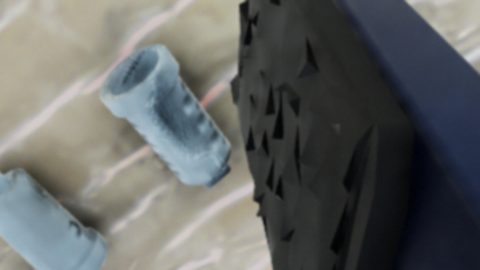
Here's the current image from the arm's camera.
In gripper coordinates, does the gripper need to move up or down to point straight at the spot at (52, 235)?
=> down
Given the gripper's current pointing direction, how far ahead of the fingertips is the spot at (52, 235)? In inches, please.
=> 1.9 in
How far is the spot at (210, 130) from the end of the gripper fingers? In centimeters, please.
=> 7.3 cm
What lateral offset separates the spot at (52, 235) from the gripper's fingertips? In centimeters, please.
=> 1.8 cm left
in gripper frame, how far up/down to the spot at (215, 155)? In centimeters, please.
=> 5.3 cm down
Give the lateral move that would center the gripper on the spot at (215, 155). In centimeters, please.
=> 1.9 cm right
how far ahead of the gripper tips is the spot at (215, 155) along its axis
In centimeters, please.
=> 5.0 cm
